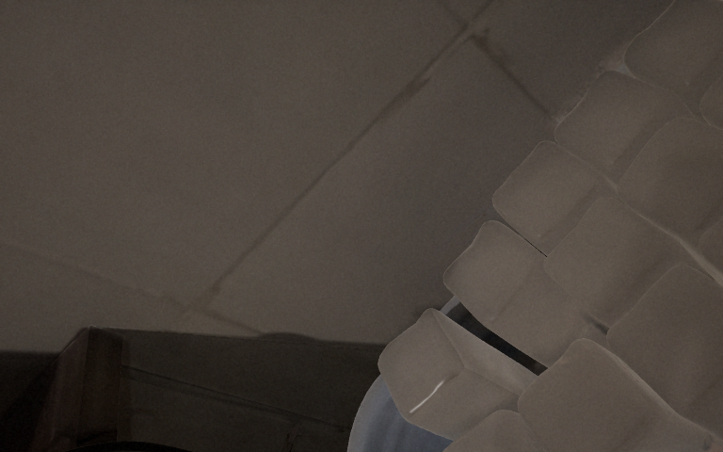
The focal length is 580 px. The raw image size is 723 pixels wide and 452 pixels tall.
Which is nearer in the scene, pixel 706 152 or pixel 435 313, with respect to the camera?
pixel 706 152

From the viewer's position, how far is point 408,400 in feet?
0.837

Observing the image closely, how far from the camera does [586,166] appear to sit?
0.244 m

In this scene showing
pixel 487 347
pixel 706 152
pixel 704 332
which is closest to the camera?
pixel 704 332

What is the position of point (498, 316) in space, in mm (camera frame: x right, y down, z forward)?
(59, 39, 248)

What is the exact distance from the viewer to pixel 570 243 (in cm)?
23.5

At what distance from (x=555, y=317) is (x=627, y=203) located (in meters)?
0.059

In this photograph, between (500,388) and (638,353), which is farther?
(500,388)

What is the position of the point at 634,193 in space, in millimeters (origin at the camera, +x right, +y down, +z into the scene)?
(106, -13, 224)

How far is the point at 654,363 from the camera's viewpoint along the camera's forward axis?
195mm

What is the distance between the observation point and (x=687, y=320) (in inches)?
7.57

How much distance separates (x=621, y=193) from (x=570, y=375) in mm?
75

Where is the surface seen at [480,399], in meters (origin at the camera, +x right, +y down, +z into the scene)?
(0.053, 0.077, 0.256)

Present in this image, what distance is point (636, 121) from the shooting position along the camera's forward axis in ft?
0.765

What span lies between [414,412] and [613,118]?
15.2cm

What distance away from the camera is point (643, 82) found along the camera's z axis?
0.243 meters

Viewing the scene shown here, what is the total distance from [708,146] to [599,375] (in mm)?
92

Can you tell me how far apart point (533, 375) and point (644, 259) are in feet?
0.374

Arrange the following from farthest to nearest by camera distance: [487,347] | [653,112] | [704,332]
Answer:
[487,347] > [653,112] > [704,332]

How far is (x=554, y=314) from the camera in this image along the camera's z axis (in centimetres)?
25.5

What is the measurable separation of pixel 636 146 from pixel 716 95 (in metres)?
0.032

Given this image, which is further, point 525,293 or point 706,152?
point 525,293

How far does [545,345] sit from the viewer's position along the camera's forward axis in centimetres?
26.0
